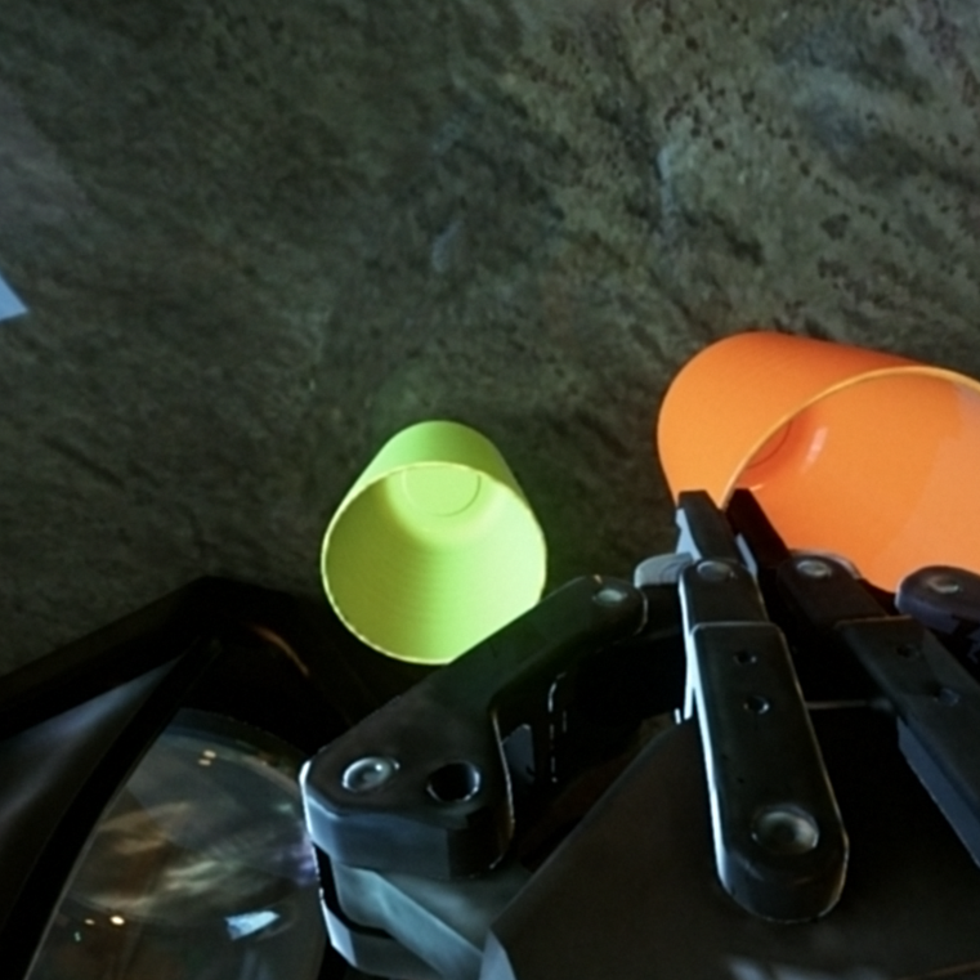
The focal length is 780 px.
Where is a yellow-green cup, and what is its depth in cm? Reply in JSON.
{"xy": [474, 529], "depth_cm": 34.8}
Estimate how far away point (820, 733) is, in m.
0.10
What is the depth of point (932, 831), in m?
0.08
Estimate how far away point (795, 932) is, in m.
0.07
